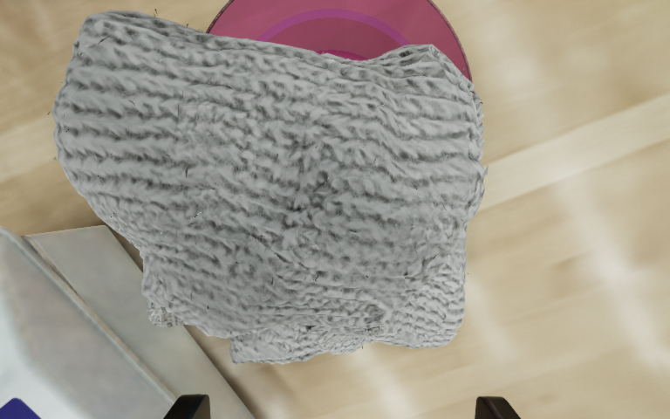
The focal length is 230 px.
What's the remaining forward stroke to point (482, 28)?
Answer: 8.1 cm.
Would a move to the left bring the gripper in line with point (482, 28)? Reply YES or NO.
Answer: NO.
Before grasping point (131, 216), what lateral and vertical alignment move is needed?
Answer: 6.7 cm to the left, 5.6 cm up.
